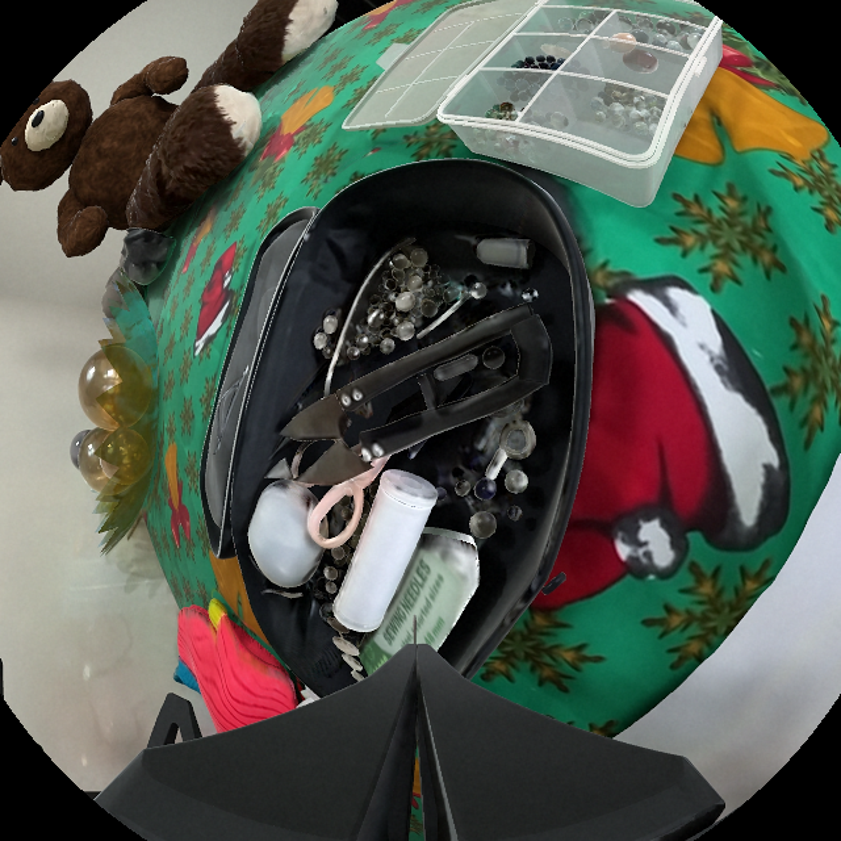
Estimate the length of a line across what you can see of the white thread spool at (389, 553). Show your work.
Physical size ≈ 1.7 cm
Edge pixels: (358, 542), (408, 561)
Size in pixels = √((408 − 358)² + (561 − 542)²) = 53 px
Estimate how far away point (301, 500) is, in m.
0.13
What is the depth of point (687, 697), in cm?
6.1
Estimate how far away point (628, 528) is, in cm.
8.4
